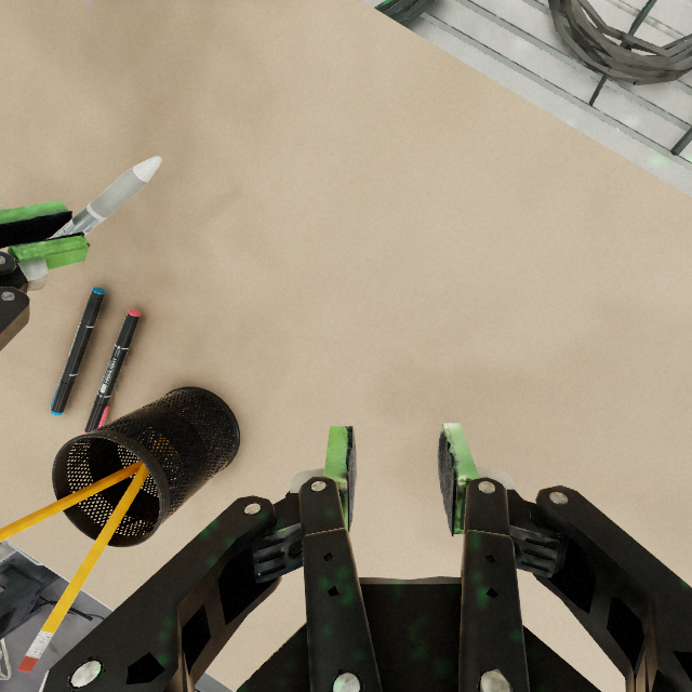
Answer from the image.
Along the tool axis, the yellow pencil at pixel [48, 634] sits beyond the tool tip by two centimetres.
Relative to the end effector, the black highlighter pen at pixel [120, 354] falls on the left.
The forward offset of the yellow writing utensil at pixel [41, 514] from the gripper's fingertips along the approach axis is six centimetres.
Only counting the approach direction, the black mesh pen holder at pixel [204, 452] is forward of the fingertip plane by twelve centimetres.
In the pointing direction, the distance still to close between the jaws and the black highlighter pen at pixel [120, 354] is eighteen centimetres.
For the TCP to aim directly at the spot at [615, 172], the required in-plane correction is fourteen centimetres to the right and twelve centimetres up.
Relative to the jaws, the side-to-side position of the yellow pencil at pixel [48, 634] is twenty centimetres to the left.
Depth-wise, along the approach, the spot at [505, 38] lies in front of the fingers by thirty centimetres.
